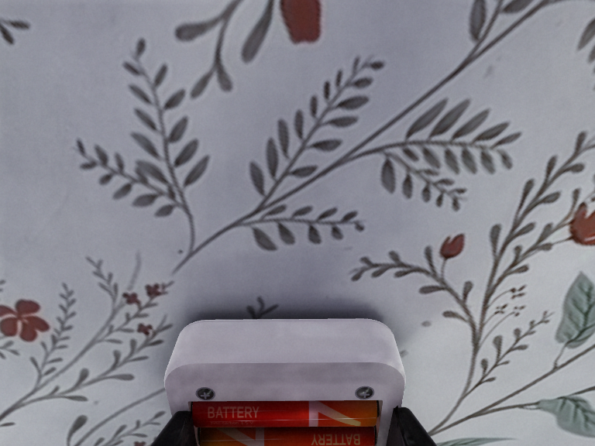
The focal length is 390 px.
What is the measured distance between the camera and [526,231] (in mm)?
90

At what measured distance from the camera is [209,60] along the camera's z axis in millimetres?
74

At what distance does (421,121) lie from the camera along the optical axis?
0.079 m

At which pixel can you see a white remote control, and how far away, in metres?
[352,361], 0.084 metres

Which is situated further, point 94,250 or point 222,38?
point 94,250

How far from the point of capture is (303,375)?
86 millimetres

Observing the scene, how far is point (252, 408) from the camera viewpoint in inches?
3.57

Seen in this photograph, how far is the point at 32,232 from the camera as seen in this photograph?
9.1cm

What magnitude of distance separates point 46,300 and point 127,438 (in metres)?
0.055

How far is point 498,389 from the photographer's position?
113 millimetres

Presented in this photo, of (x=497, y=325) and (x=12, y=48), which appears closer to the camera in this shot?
(x=12, y=48)

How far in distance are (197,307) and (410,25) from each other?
0.261 ft

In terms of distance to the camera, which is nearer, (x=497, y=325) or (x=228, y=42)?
(x=228, y=42)

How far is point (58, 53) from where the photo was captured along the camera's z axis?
74 millimetres

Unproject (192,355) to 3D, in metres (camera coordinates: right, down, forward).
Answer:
(-0.023, 0.029, 0.086)

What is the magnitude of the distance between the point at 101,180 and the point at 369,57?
6.2 cm

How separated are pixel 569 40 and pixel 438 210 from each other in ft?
0.130

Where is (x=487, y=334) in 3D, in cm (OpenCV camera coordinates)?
(5.1, 3.0, 10.4)
